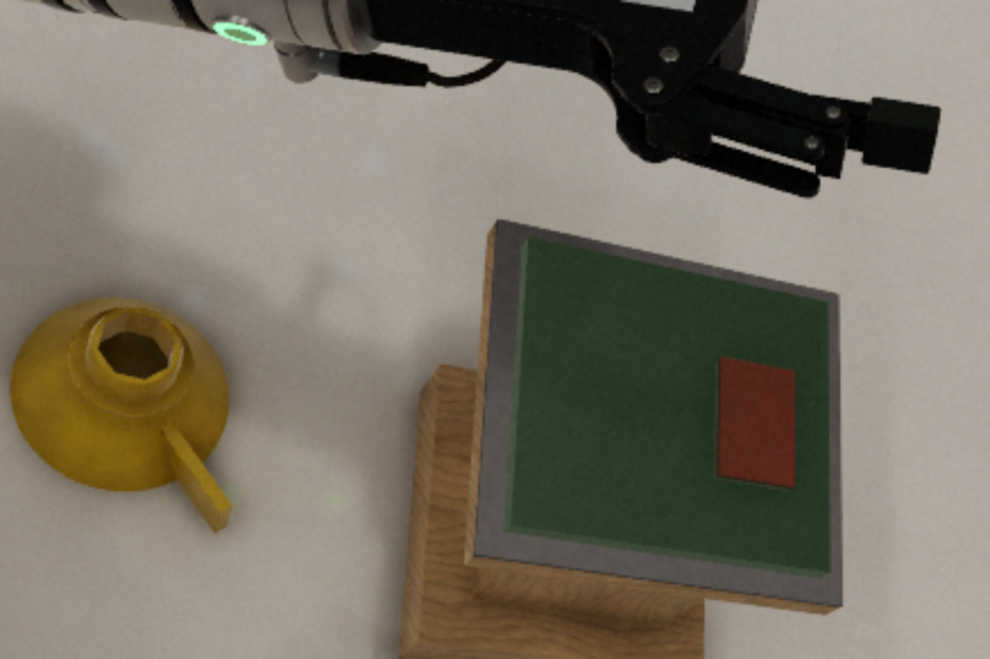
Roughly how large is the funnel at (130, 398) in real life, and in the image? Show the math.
Real size ≈ 7.3 cm
Endpoints: (16, 357), (223, 432)
Size in the image = √((223 - 16)² + (432 - 357)²) = 220 px
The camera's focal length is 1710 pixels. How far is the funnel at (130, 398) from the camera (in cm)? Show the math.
Distance from the camera = focal length · real size / size in the image = 1710 · 7.3 / 220 = 56.7 cm
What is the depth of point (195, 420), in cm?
60.0
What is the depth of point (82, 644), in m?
0.574
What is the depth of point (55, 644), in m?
0.571
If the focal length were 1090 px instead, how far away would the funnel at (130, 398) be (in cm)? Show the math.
Distance from the camera = focal length · real size / size in the image = 1090 · 7.3 / 220 = 36.2 cm
